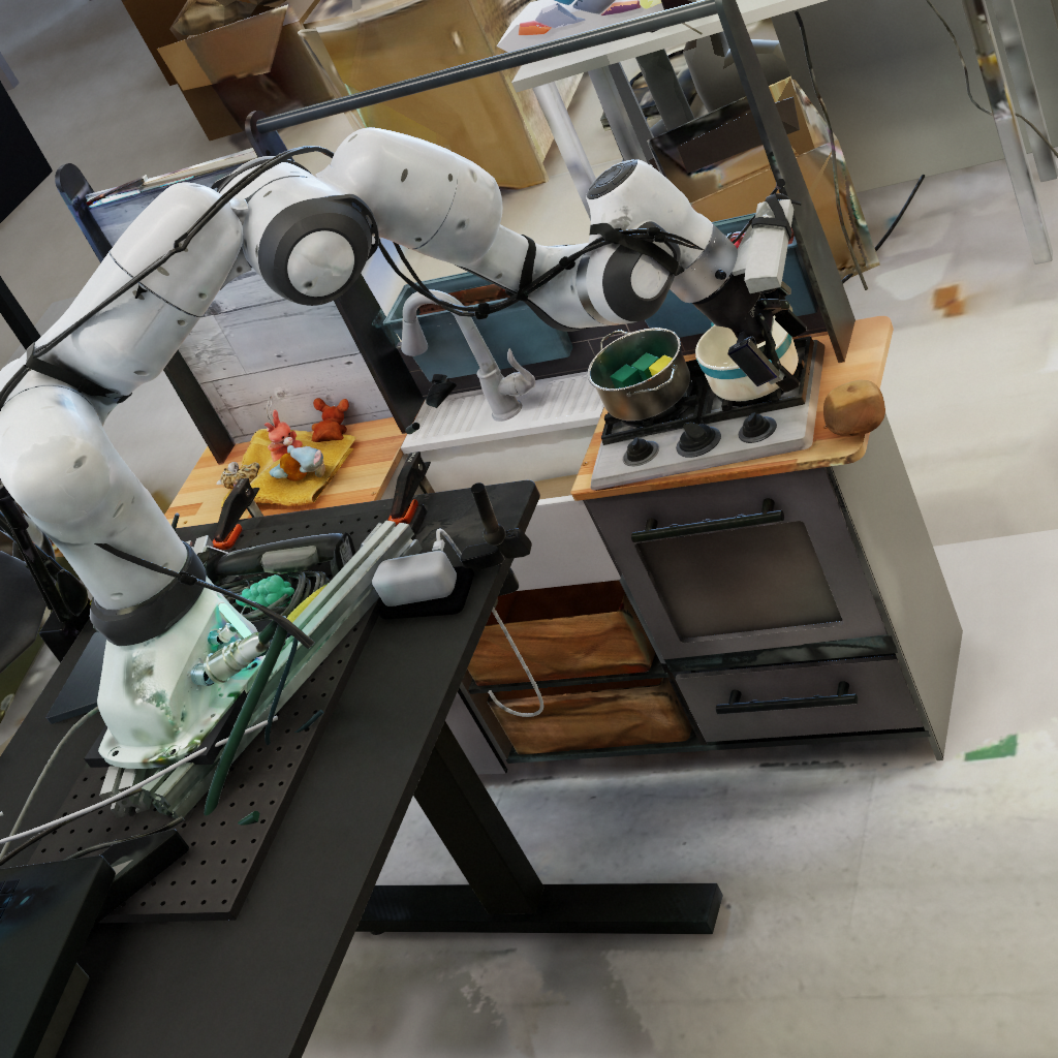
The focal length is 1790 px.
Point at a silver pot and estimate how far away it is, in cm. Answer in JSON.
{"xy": [620, 353], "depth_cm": 241.9}
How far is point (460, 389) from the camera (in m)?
2.669
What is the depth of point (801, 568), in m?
2.374
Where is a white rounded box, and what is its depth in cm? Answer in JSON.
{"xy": [403, 583], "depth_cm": 200.4}
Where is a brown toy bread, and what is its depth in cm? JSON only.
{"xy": [859, 415], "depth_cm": 217.1}
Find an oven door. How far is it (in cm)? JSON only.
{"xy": [702, 586], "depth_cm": 243.7}
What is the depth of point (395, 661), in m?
1.973
